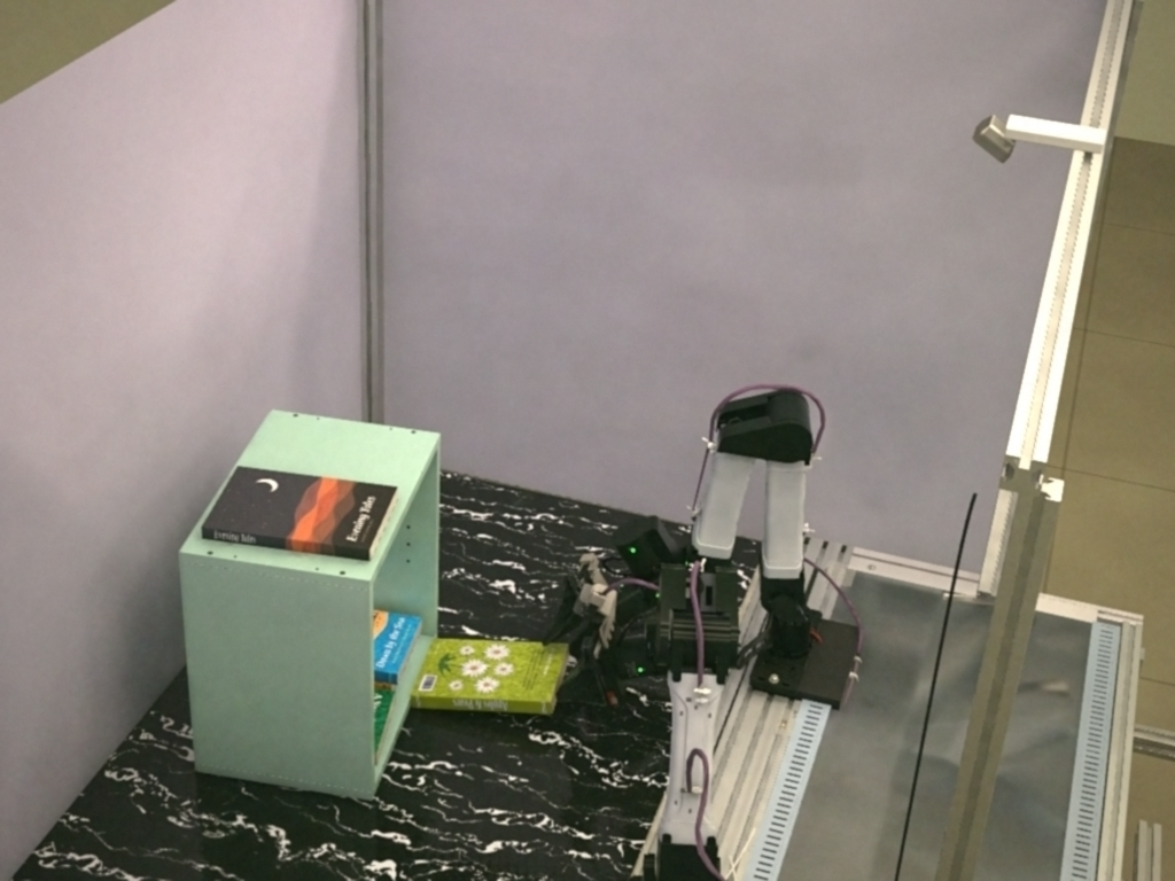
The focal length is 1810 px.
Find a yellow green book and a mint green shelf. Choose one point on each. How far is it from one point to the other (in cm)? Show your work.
Yellow green book: pixel (528, 667), depth ≈ 252.0 cm
Mint green shelf: pixel (271, 708), depth ≈ 228.6 cm
Gap in the image plane ≈ 31.8 cm
Depth gap = 252.0 - 228.6 = 23.4 cm
Distance = sqrt(gap in the image plane^2 + depth gap^2) = sqrt(31.8^2 + 23.4^2) = 39.5 cm
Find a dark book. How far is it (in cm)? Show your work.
Location: (334, 516)
Edge pixels: (215, 501), (386, 524)
Size in the image = sqrt((386 - 215)^2 + (524 - 501)^2) = 173 px
True size ≈ 21.7 cm
Distance from the camera = focal length * true size / size in the image = 1810 * 21.7 / 173 = 227.0 cm
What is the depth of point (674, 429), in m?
2.892
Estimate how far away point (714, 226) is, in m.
2.695
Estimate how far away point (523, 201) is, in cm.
277.2
